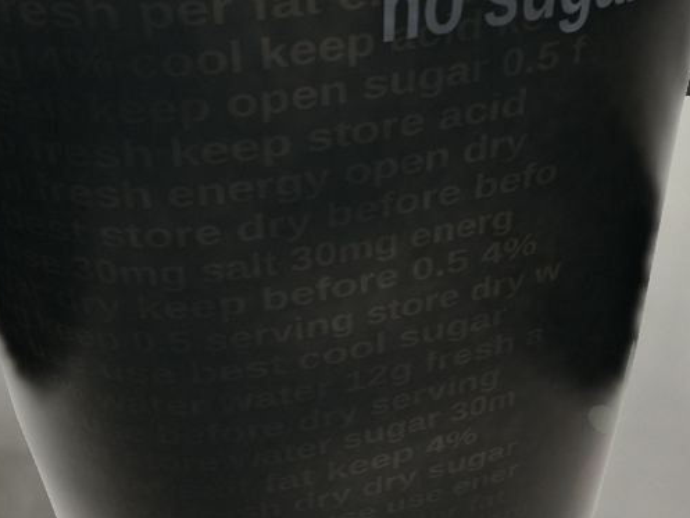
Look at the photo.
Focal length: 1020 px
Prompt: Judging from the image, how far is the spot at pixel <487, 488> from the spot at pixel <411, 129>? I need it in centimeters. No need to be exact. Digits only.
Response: 4

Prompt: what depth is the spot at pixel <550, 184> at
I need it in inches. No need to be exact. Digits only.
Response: 3

